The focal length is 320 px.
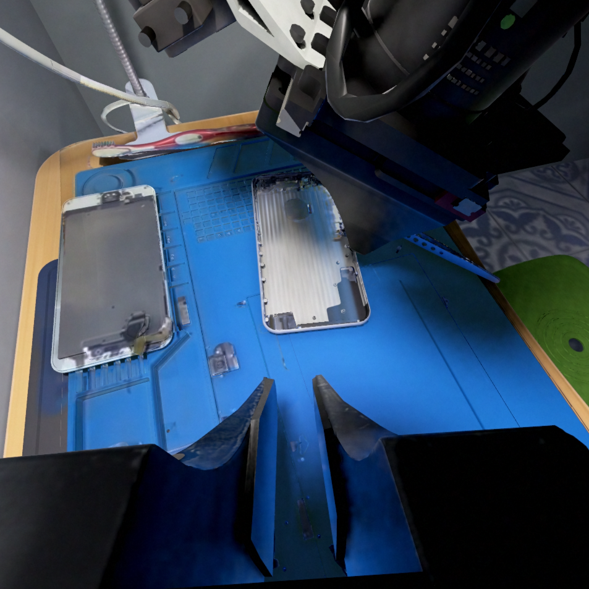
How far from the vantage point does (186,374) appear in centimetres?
21.0

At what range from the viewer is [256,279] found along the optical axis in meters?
0.247

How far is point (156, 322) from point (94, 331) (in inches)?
1.56

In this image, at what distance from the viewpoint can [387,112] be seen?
0.248ft

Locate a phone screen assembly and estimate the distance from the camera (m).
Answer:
(118,255), 0.238 m

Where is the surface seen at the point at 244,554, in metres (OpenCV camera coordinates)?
(-0.012, 0.061, 0.074)

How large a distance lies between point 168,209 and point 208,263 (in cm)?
6.8

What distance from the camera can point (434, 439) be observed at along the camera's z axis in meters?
0.033

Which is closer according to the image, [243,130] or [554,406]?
[554,406]

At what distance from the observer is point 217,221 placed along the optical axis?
277mm

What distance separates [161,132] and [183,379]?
0.261 meters

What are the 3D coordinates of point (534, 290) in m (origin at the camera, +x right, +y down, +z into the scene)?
(0.394, -0.006, 0.528)

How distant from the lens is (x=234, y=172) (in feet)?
1.006

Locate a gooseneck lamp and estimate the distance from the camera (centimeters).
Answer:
(139, 85), 31.3 centimeters

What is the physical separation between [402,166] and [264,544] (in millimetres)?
135

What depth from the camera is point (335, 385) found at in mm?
208

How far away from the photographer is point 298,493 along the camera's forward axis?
17.8 centimetres

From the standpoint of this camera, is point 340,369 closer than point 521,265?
Yes

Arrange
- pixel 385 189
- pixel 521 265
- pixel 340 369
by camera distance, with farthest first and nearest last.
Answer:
pixel 521 265
pixel 340 369
pixel 385 189
